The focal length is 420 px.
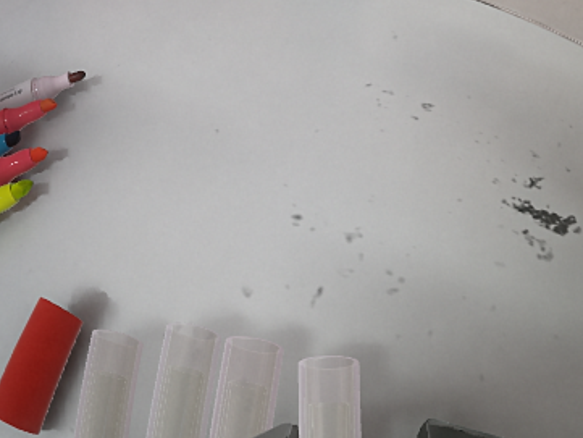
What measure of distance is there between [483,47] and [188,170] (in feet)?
0.496

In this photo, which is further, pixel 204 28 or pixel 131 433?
pixel 204 28

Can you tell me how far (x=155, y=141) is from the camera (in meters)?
0.158

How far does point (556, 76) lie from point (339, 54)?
10.7cm

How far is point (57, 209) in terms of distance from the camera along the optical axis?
0.144 m

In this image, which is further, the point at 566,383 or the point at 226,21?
the point at 226,21

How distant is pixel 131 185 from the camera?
0.481 ft

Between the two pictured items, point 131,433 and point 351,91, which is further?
point 351,91

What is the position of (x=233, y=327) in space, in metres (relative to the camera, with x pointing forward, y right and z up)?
(0.114, -0.017, -0.030)

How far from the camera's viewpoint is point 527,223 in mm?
124

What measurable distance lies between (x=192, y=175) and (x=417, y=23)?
139 mm

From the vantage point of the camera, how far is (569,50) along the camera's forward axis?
18.0 cm

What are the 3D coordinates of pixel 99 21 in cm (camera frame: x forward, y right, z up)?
(22.6, -12.3, 12.6)

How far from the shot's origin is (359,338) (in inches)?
4.30

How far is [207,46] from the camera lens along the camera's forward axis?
192mm

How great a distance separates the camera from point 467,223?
0.126 m

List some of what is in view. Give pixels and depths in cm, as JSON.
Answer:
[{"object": "clear pen cap", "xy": [189, 398], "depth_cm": 9.0}, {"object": "red pen cap", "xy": [39, 383], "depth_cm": 9.6}]

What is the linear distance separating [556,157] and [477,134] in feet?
0.111
